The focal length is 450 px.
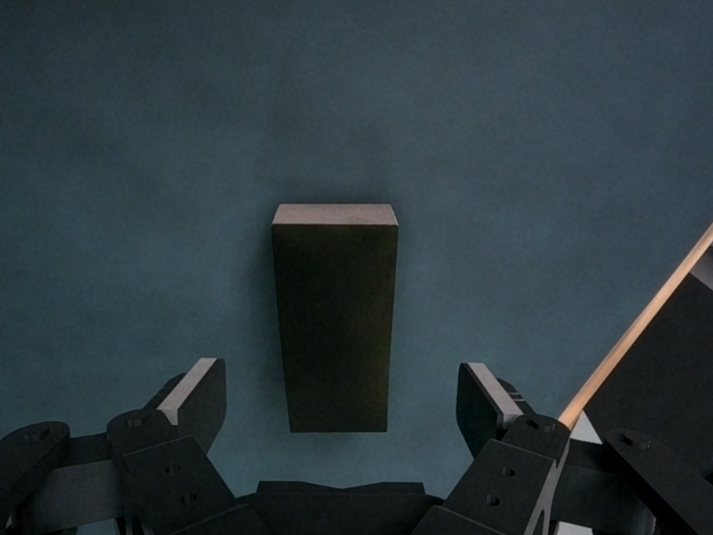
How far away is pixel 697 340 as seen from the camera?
11.91 inches

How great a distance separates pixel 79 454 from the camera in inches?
3.79

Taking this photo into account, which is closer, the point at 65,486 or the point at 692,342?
the point at 65,486

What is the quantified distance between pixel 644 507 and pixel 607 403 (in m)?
0.306

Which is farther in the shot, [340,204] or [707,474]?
[707,474]

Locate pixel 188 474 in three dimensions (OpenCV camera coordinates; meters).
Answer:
(-0.028, 0.035, 0.075)

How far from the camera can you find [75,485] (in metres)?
0.093

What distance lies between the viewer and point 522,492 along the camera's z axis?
73mm

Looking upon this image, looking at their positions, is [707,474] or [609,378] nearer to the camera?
[707,474]

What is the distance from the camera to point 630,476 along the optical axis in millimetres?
89

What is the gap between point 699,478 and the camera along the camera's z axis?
0.085m

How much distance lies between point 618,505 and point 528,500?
0.040 m

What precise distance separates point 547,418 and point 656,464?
22mm

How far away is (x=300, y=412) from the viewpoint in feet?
0.697

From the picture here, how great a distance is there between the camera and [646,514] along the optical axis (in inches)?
3.71

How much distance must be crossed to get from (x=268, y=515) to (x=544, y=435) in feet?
0.203

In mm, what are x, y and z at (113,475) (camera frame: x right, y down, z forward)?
(-52, 44, 96)
